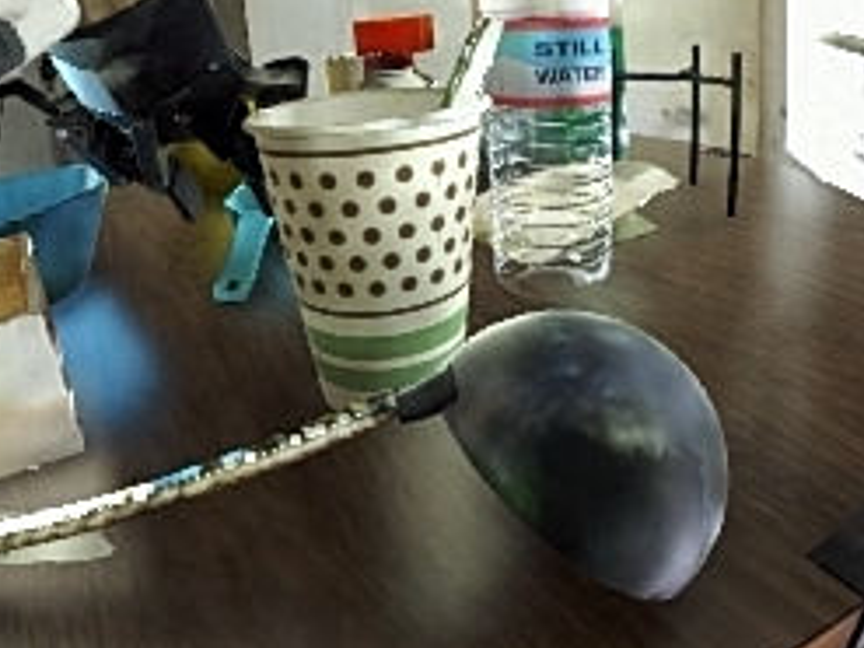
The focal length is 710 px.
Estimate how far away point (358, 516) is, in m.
0.219
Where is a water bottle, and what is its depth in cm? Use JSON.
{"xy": [561, 159], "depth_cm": 31.8}
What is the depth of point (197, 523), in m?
0.220
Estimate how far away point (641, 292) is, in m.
0.354
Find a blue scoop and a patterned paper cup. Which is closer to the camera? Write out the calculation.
Blue scoop: pixel (253, 225), depth ≈ 43.5 cm
Patterned paper cup: pixel (404, 162), depth ≈ 21.9 cm
Depths: 21.9 < 43.5
Closer: patterned paper cup
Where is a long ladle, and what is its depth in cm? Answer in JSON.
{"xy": [568, 422], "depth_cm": 14.6}
